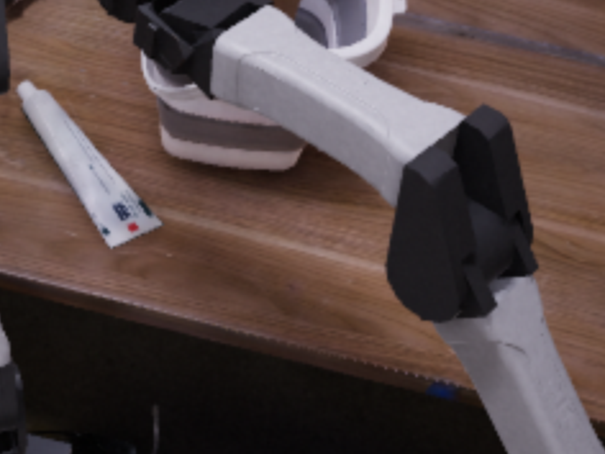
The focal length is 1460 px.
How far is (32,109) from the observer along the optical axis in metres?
1.399

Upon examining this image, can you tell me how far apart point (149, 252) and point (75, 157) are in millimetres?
120

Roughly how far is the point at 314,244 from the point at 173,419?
933 mm

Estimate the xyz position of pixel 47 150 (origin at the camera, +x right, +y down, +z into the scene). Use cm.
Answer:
(-24.4, -7.4, 139.0)

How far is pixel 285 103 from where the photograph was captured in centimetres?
104.1

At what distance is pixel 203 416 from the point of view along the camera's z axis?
227.3 centimetres

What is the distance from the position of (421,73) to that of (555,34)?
0.596 feet

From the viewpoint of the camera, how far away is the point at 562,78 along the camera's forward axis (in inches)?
63.60

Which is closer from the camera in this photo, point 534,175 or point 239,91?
point 239,91

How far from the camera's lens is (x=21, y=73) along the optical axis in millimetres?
1462

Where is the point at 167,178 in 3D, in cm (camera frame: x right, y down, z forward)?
(-13.0, -4.7, 141.2)

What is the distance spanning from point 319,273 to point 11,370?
39.9cm

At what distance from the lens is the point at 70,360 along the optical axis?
90.13 inches

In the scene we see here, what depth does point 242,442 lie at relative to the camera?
7.408 feet

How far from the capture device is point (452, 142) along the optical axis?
39.64 inches

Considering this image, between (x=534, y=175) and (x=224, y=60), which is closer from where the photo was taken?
(x=224, y=60)

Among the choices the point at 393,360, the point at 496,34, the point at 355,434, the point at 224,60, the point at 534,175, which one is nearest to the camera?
the point at 224,60
